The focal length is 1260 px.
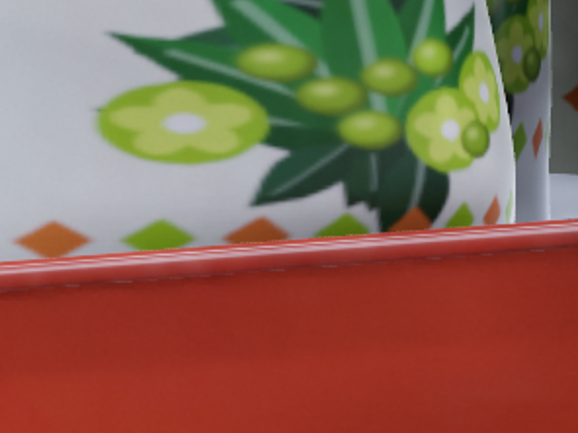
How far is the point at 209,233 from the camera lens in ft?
0.88

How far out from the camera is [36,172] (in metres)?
0.27

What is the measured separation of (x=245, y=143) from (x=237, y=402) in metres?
0.05

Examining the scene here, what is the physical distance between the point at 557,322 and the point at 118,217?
0.09 m

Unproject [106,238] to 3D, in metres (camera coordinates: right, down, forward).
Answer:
(-0.040, 0.005, 0.273)

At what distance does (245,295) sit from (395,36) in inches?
2.36

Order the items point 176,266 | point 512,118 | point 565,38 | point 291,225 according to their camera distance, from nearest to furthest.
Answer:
point 176,266, point 291,225, point 512,118, point 565,38

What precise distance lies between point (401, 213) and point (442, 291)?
0.062ft

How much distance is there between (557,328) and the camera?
0.842ft

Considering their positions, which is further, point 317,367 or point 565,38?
point 565,38

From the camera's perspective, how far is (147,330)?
24.8 cm

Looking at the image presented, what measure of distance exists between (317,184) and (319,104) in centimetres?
1.7

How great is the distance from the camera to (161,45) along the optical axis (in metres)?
0.26

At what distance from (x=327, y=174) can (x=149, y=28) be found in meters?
0.05

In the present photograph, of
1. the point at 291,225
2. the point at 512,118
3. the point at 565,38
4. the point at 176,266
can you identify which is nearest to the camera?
the point at 176,266

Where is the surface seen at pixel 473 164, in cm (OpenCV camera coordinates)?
(3.8, -1.1, 26.2)

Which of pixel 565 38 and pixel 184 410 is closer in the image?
pixel 184 410

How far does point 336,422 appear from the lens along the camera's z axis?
0.836 ft

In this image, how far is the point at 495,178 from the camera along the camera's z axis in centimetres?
26.6

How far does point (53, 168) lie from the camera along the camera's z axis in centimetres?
27.3

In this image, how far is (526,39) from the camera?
0.32 m

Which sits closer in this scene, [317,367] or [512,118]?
[317,367]

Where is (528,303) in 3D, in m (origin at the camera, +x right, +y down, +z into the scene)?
(0.048, 0.017, 0.255)
